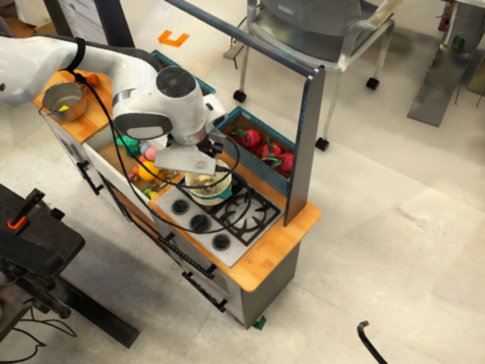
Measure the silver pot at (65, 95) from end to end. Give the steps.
True size ~ 13.6 cm
Opposite edges: (62, 121), (63, 81)
Apparent size = sqrt((63 - 62)**2 + (121 - 81)**2) = 40 px
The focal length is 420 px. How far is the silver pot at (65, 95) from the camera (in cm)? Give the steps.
Distance from the camera = focal length * true size / apparent size = 420 * 13.6 / 40 = 142.8 cm
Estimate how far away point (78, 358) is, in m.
1.526
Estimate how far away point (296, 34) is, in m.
1.761
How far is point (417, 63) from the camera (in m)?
2.264
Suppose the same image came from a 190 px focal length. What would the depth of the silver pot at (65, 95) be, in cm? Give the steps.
Distance from the camera = focal length * true size / apparent size = 190 * 13.6 / 40 = 64.6 cm
